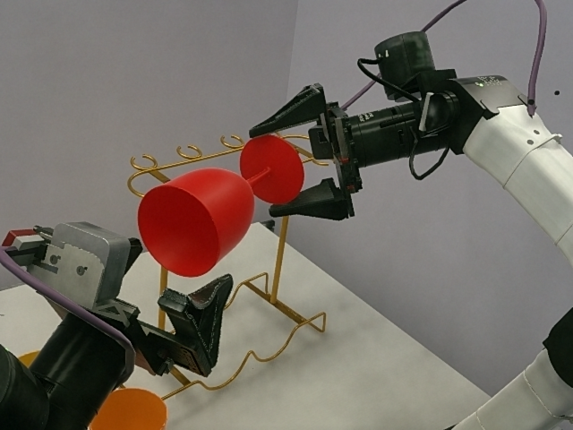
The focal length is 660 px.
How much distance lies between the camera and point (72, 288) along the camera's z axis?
0.395m

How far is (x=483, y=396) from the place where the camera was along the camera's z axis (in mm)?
1035

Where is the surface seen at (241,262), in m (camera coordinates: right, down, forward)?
(-0.090, 0.093, 1.303)

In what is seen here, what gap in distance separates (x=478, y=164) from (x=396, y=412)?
0.498 metres

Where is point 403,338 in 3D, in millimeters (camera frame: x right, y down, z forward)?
(203, 214, 1144)

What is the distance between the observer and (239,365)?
1.036 metres

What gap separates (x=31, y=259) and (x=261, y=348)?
71.2 cm

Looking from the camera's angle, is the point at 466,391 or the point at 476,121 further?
the point at 466,391

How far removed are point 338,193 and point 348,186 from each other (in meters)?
0.030

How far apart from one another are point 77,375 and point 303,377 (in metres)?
0.634

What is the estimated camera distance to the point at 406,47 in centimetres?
69.0

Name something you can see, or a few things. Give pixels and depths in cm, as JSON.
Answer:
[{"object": "red wine glass", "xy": [208, 218], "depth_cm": 62.0}, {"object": "gold wine glass rack", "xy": [180, 377], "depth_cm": 93.0}]

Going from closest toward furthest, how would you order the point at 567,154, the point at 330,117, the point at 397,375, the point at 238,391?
the point at 567,154, the point at 330,117, the point at 238,391, the point at 397,375

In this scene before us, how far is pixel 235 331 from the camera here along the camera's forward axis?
1110 millimetres

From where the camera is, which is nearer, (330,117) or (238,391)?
(330,117)

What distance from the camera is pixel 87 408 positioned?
43.6 cm

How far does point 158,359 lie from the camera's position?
1.610ft

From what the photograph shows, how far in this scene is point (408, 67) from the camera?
27.13 inches
